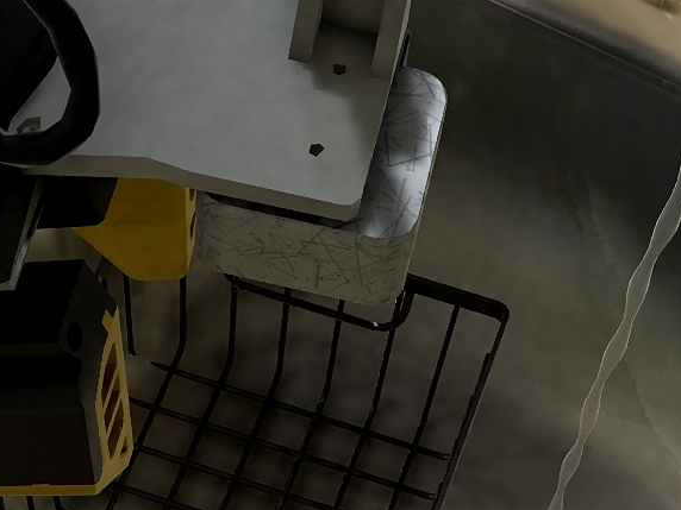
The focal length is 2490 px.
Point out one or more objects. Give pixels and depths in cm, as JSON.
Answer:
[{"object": "black wire basket", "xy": [444, 293], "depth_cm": 102.3}]

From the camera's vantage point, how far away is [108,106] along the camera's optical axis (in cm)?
46.3

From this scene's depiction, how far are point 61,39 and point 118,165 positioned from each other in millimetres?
36

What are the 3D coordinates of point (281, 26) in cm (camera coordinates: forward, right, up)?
(47.2, -1.1, 4.3)

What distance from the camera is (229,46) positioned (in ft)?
1.534

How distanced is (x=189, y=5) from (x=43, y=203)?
0.047 m

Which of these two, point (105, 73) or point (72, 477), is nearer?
point (105, 73)

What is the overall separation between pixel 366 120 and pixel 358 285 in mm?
32

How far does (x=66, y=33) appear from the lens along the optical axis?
42.6 centimetres

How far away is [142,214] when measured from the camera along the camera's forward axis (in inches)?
22.02

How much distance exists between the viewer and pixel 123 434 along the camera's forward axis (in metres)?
0.528

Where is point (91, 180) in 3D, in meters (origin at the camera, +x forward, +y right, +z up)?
(0.478, -0.048, 0.014)

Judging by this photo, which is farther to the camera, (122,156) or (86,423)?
(86,423)

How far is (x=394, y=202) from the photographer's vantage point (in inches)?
18.10

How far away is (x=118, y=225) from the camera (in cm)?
56.5

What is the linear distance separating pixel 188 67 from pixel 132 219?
0.337 ft

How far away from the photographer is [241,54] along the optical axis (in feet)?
1.532
